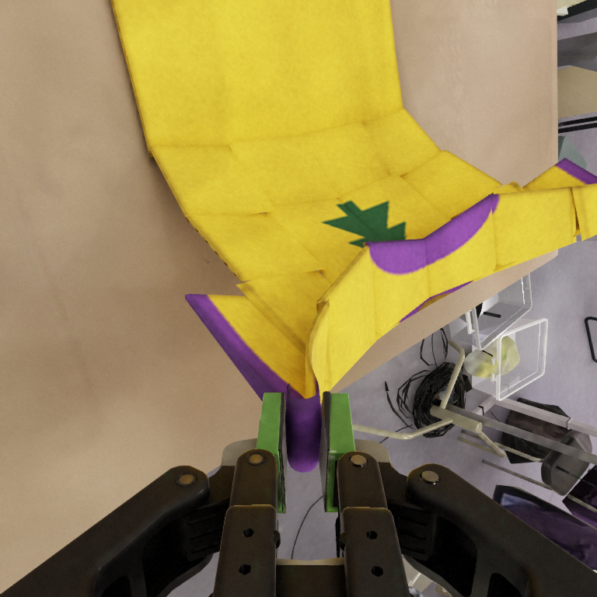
Seen from the camera, point (18, 411) lies at a depth of 0.34 meters.
For point (465, 64) versus point (439, 151), closer to the camera is point (439, 151).
Between point (236, 476) and point (354, 60), the one that comes first in depth is point (236, 476).
